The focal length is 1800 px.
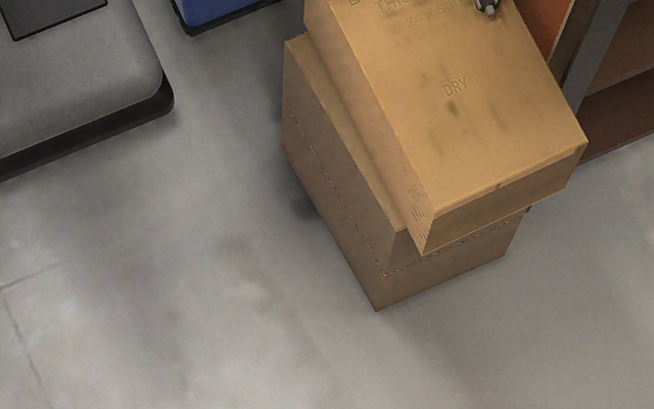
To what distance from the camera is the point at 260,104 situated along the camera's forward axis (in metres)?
2.811

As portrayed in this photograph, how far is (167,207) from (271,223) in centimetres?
16.2

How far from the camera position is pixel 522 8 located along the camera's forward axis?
225.1cm

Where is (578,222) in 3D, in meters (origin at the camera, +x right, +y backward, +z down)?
(0.389, -2.772, 0.028)

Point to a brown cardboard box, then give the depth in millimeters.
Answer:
(482, 155), 2138 millimeters

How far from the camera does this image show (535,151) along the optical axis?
2.142 metres

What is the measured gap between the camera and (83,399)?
8.731 feet

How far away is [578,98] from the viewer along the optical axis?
90.41 inches

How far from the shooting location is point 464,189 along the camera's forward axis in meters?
2.125

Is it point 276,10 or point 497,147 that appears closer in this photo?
point 497,147

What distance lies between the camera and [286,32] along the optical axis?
9.349 feet

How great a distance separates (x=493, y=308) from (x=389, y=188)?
0.486m

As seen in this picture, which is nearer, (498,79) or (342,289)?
(498,79)

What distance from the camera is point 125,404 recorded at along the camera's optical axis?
2661mm

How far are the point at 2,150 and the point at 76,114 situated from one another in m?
0.119

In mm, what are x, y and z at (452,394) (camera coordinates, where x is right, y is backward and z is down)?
(187, -2684, 283)

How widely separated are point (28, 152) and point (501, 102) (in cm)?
82.8

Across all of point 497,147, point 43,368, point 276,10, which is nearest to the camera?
point 497,147
